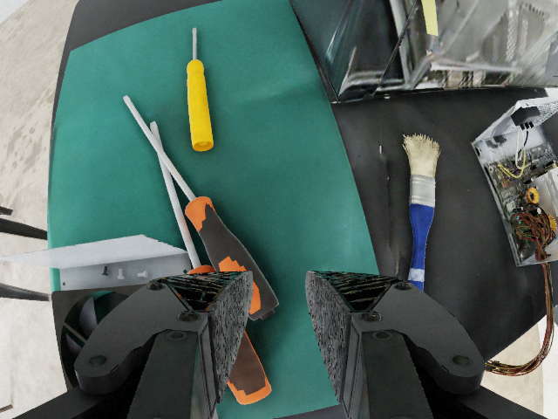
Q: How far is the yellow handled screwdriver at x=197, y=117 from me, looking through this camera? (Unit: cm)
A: Roughly 23.7 cm from the viewpoint.
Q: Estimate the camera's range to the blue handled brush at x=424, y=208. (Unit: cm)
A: Depth: 22.7 cm.
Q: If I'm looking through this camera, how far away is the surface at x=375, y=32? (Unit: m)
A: The camera is 0.170 m from the surface at x=375, y=32.
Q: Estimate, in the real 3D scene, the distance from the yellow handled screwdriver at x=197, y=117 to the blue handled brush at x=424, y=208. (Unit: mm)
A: They're about 212 mm apart.
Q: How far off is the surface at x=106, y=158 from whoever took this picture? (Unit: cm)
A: Close to 24.7 cm.
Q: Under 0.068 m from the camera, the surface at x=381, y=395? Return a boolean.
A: True
